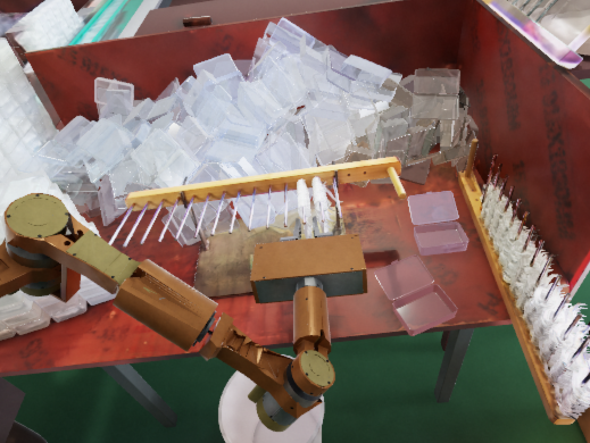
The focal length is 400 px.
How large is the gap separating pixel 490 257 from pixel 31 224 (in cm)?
68.4

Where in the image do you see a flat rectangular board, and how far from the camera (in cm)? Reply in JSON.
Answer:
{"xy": [219, 264], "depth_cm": 79.4}

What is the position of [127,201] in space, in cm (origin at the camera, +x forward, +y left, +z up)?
(72.9, 30.4, 3.6)

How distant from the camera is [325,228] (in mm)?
697

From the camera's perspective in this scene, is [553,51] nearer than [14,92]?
Yes

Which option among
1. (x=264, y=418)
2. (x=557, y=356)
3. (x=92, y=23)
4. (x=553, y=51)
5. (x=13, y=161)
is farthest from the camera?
(x=92, y=23)

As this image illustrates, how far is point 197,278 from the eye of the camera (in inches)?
30.53

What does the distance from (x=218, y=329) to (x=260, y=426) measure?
1.126m

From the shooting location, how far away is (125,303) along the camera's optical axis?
41.2 cm

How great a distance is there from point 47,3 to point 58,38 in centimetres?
16.8

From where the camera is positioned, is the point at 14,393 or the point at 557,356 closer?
the point at 557,356

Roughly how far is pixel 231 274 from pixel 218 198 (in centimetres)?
15.1

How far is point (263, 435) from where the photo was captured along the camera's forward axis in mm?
1373

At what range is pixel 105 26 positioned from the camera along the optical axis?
1.740 metres

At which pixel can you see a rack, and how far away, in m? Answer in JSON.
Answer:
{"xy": [509, 14], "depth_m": 0.678}

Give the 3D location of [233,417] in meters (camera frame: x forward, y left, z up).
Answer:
(1.227, 0.187, -0.594)

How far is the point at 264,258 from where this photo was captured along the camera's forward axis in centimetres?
57.7

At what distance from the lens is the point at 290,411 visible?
1.419 ft

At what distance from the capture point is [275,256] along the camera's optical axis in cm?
57.8
